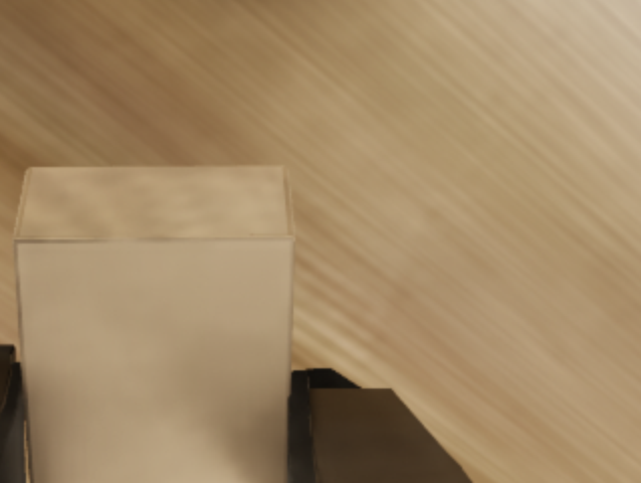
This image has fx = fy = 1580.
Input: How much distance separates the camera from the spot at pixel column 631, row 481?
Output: ~11.2 inches
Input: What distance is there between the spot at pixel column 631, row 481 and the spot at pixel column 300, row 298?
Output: ~2.8 inches
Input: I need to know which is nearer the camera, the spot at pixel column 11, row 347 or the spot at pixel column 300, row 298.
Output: The spot at pixel column 11, row 347
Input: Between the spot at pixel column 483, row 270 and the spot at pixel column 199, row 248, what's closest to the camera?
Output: The spot at pixel column 199, row 248
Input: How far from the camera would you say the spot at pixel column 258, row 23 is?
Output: ~9.1 inches
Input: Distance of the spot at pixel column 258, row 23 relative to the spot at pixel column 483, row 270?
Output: ~2.3 inches
